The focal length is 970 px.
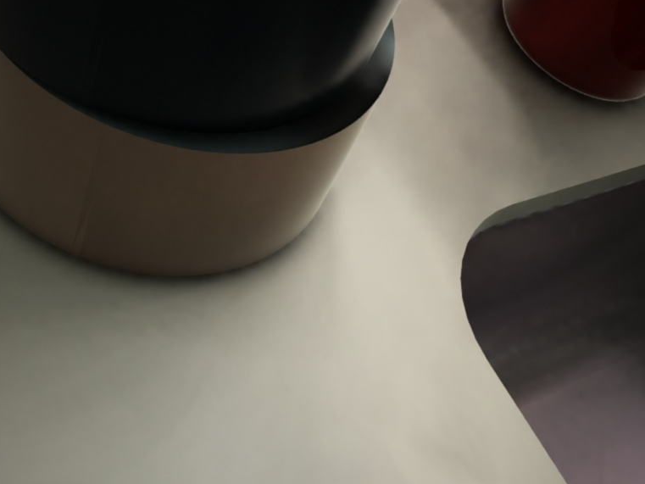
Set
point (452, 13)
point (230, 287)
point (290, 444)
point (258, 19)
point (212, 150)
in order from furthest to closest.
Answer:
point (452, 13)
point (230, 287)
point (290, 444)
point (212, 150)
point (258, 19)

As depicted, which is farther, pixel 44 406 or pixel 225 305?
pixel 225 305

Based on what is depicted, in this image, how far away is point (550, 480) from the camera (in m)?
0.26

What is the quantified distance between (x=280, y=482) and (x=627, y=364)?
1.026ft

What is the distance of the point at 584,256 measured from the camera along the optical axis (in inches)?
16.47

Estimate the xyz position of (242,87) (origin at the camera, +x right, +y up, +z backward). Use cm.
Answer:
(-1.7, 3.3, -20.7)

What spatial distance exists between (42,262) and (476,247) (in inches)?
5.90

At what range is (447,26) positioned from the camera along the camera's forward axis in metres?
0.36

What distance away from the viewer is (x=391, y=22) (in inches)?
10.36

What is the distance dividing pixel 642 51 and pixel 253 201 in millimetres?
172

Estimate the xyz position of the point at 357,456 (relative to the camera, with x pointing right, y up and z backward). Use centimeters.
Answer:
(0.9, -5.4, -24.4)

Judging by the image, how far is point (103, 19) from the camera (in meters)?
0.19

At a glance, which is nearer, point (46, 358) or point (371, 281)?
point (46, 358)

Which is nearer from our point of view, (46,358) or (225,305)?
(46,358)

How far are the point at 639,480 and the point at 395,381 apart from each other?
0.817 ft

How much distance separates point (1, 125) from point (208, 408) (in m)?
0.08

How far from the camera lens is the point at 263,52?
200 mm

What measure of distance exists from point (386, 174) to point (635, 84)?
111 millimetres

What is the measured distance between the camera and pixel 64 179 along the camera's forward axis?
227mm

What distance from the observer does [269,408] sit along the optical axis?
0.799 feet

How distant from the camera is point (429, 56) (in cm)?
34.6

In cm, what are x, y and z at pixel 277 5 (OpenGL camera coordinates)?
(-0.9, 4.6, -19.0)

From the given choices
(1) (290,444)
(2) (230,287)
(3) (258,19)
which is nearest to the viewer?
(3) (258,19)
